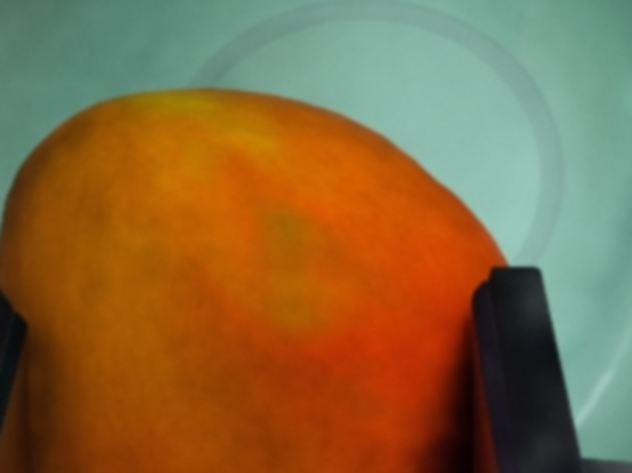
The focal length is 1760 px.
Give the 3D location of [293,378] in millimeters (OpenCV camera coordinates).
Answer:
(-2, 12, 152)

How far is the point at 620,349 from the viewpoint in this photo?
27.4 cm

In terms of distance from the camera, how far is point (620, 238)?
0.268m

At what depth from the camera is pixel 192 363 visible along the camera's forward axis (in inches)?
5.96

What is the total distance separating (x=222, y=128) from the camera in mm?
158

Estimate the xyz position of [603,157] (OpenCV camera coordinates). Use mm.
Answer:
(43, -12, 263)

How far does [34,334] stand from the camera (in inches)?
6.22

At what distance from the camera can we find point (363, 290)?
0.156 metres

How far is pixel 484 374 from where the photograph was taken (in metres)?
0.151

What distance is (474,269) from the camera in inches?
6.44

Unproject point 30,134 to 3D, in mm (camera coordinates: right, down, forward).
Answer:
(-41, -15, 252)

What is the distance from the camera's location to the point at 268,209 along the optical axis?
15.5 centimetres

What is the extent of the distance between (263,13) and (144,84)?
0.020 meters

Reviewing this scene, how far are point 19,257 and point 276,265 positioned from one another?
0.024 meters
